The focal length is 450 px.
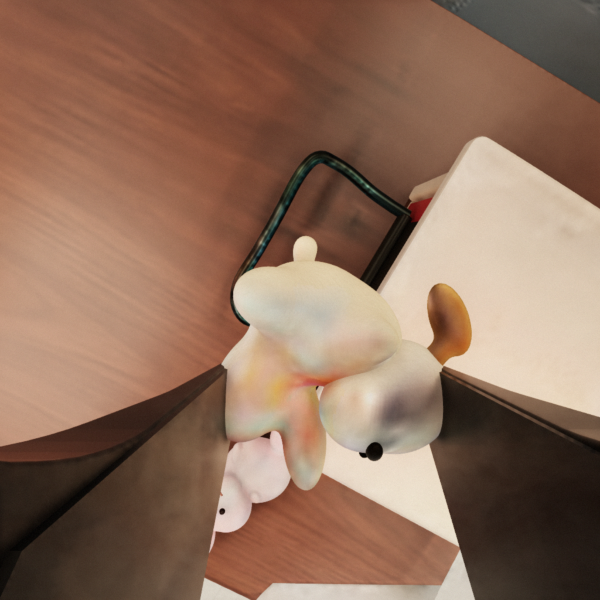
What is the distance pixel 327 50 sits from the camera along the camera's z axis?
26.3 cm

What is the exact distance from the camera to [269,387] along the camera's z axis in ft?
0.350

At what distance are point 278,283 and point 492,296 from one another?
0.393 feet

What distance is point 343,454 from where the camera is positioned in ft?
0.617

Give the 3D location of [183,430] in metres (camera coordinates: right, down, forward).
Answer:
(-0.020, 0.022, 0.074)

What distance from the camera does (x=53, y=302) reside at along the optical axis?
0.284 m

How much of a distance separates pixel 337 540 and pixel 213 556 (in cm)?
8.6

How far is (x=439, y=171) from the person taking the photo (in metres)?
0.273

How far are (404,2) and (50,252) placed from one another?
0.857ft

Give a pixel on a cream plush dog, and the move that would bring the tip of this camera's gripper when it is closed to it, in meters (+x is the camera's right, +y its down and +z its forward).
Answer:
(382,414), offset (0.011, 0.004, -0.029)

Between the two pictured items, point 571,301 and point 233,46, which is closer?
point 571,301

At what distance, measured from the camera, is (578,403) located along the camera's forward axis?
18.5cm

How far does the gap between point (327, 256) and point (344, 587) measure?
23.2 centimetres

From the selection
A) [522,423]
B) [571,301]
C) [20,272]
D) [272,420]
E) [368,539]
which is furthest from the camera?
[368,539]

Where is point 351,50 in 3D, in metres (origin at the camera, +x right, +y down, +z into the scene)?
(0.031, -0.147, 0.263)

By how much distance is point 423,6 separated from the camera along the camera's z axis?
0.853 ft

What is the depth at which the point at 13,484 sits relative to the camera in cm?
3.4

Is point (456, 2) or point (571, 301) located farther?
point (456, 2)
